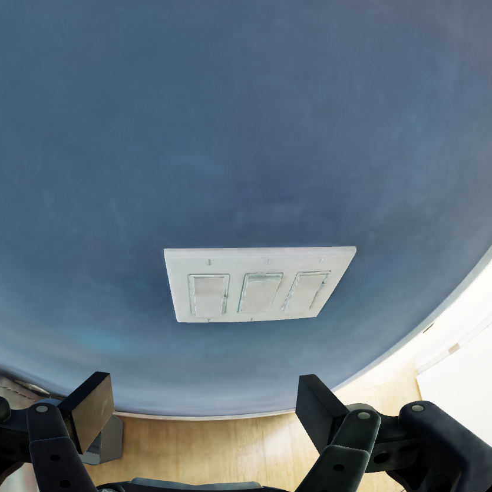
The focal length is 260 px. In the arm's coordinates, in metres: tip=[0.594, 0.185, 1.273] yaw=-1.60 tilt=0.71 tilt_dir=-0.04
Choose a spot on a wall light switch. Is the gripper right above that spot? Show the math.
Wall light switch: at (223, 263)
Where the gripper would land: (210, 437)
Error right in the image ≈ 0.012 m
Error up in the image ≈ 0.099 m
Image right, in the arm's axes = (cos(yaw), sin(yaw)) = (cos(-1.60), sin(-1.60)) = (-0.029, -1.000)
Image up, in the arm's axes = (-sin(yaw), cos(yaw)) = (1.000, -0.029)
Move = error right * image right + error up * image up = 0.012 * (-0.029, -1.000) + 0.099 * (1.000, -0.029) = (0.099, -0.015) m
Target = tip + move = (0.594, 0.185) + (0.099, -0.015) = (0.693, 0.170) m
Length of the move = sqrt(0.099^2 + (-0.015)^2) = 0.100 m
Lined up (within 0.02 m)? 0.100 >= 0.02, so no
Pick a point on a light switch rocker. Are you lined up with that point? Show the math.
Light switch rocker: at (211, 303)
Where the gripper would land: (210, 437)
Error right in the image ≈ 0.003 m
Error up in the image ≈ 0.096 m
Image right, in the arm's axes = (cos(yaw), sin(yaw)) = (cos(-1.60), sin(-1.60)) = (-0.029, -1.000)
Image up, in the arm's axes = (-sin(yaw), cos(yaw)) = (1.000, -0.029)
Move = error right * image right + error up * image up = 0.003 * (-0.029, -1.000) + 0.096 * (1.000, -0.029) = (0.096, -0.006) m
Target = tip + move = (0.594, 0.185) + (0.096, -0.006) = (0.690, 0.179) m
Length of the move = sqrt(0.096^2 + (-0.006)^2) = 0.096 m
Lined up (within 0.02 m)? 0.096 >= 0.02, so no
